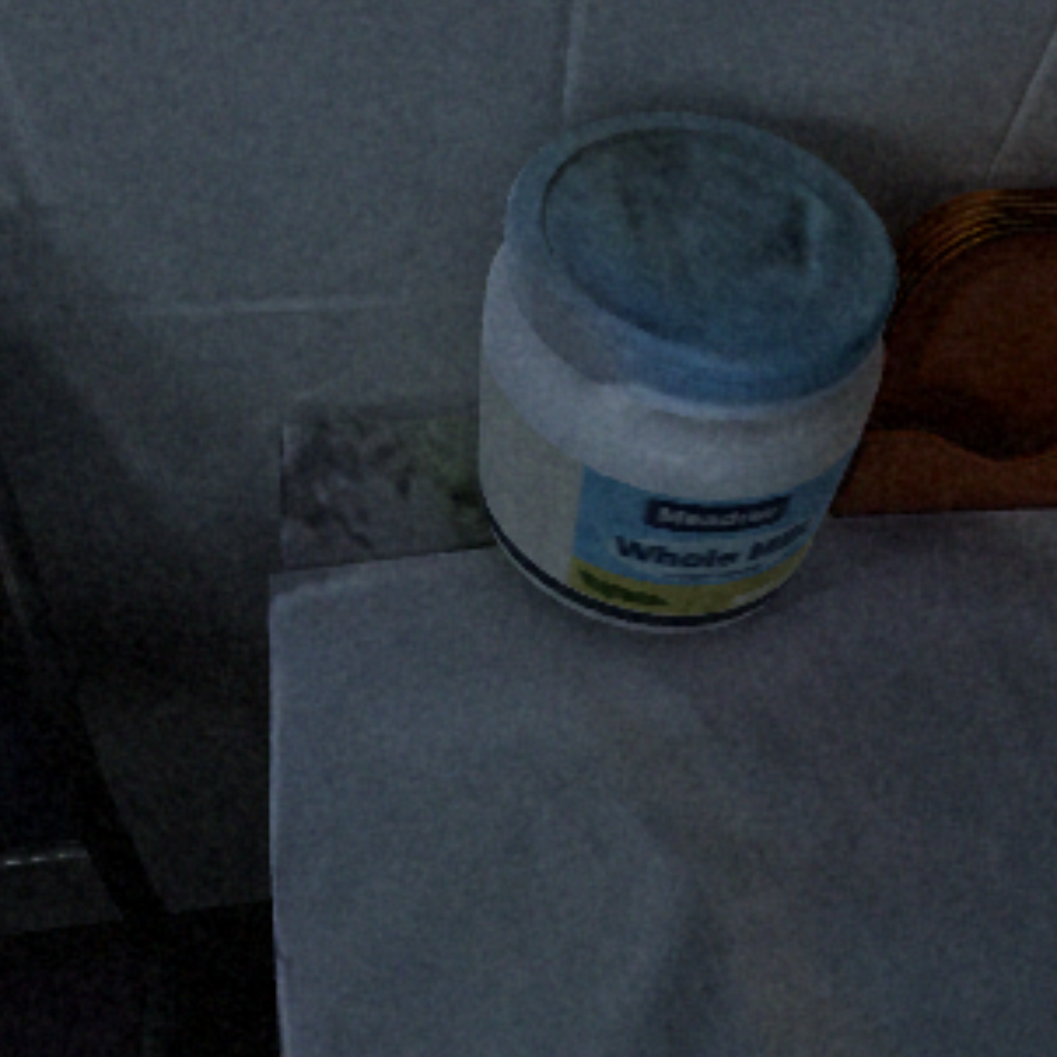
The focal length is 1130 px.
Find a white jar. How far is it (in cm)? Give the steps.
Location: (628, 533)
Edges: (480, 416), (828, 500)
Apparent span = sqrt((828 - 480)^2 + (500 - 416)^2) = 358 px
Real span: about 14.8 cm
Depth = focal length * real span / apparent span = 1130 * 14.8 / 358 = 46.7 cm
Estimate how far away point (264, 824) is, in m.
1.011
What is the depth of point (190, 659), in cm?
75.5
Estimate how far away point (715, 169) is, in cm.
43.9
